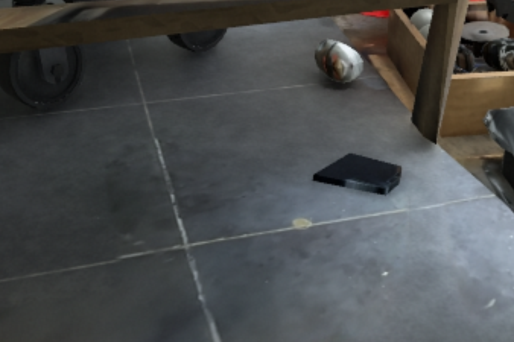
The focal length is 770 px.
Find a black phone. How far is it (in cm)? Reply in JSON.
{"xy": [367, 174], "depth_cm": 107.9}
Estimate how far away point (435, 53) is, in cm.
108.8
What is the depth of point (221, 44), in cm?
149.6
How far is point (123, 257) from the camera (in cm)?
91.5
